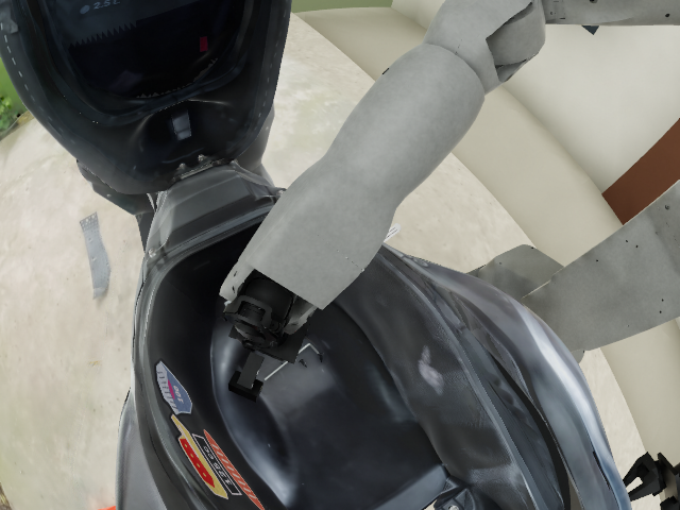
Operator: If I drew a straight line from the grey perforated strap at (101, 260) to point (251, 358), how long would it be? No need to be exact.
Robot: around 46 inches
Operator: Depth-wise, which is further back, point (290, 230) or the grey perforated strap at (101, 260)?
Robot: the grey perforated strap at (101, 260)
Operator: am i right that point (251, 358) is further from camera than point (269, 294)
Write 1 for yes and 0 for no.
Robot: 1
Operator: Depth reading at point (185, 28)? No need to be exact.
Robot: around 11 inches
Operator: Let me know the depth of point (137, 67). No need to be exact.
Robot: around 11 inches
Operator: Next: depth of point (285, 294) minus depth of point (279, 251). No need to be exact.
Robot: around 2 inches
